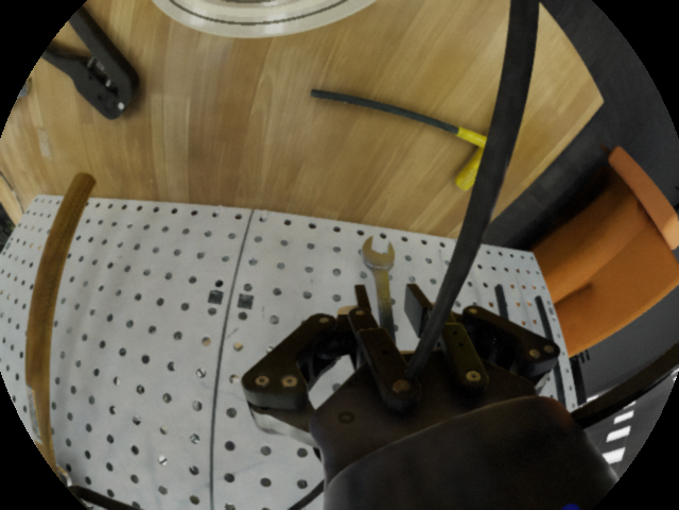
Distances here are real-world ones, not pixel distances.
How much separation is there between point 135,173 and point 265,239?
6.65 inches

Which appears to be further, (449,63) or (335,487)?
(449,63)

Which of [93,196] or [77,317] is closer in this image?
[77,317]

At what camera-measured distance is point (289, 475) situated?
119 millimetres

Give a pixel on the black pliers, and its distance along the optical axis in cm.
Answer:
[117,89], 11.2 cm

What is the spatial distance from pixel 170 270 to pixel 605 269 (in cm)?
203.3

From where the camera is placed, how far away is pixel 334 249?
272 millimetres

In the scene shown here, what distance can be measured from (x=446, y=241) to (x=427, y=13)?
0.240 metres

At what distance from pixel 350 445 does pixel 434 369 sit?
45 mm

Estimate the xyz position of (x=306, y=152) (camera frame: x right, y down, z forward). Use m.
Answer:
(-0.028, -0.086, 0.195)

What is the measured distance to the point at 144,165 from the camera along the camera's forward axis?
185 mm

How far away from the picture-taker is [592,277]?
1.037m

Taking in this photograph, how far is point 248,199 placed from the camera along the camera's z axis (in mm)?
235

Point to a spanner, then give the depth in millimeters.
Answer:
(370, 257), 194 millimeters

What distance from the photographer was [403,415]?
0.062 meters

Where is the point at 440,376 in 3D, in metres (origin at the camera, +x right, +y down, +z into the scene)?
(0.037, 0.044, 0.078)

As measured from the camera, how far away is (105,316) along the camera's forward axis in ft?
0.470

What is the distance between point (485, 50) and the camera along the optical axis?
0.373ft
